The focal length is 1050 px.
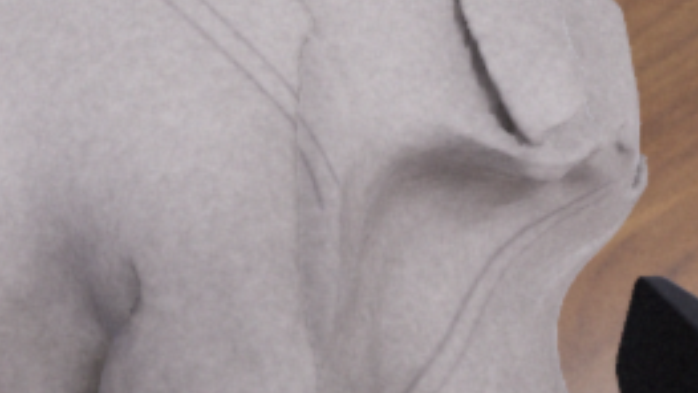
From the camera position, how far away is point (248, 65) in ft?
0.585

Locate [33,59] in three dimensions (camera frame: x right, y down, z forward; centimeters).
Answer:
(-5.5, -2.4, 17.9)

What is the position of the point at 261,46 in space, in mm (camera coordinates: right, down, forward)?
(-15, -26, 181)

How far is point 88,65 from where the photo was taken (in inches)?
6.90

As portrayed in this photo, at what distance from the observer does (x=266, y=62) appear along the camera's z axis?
180 millimetres

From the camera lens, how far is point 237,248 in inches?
6.25

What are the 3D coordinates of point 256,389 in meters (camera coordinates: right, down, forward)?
(-0.014, 0.028, 0.153)

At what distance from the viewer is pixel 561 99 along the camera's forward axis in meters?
0.190

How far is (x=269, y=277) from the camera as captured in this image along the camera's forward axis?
0.158m

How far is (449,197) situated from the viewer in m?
0.228

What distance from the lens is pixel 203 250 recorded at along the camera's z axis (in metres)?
0.158

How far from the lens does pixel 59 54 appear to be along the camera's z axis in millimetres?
178
